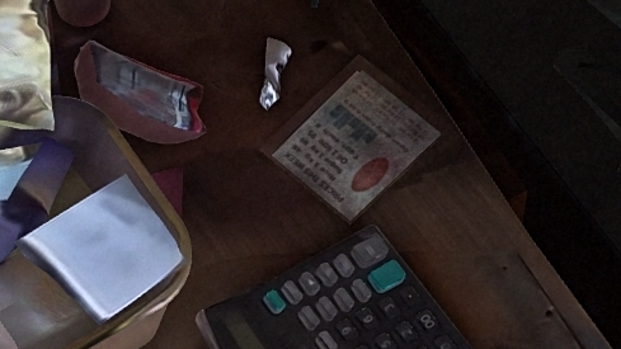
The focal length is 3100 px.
Input: Could you check which is nearer to the camera, the crumpled foil wrapper at pixel x=276, y=51 or the surface at x=506, y=17?
Output: The crumpled foil wrapper at pixel x=276, y=51, it seems.
Input: From where this photo was taken, how far away is the small snack packet at pixel x=122, y=98? Roughly is fine.
Output: The small snack packet at pixel x=122, y=98 sits about 2.1 m away.
Input: Where along the depth axis is the dark grey calculator at pixel x=304, y=320, counting from the camera? Roughly is fine.
Output: Around 2.1 m.
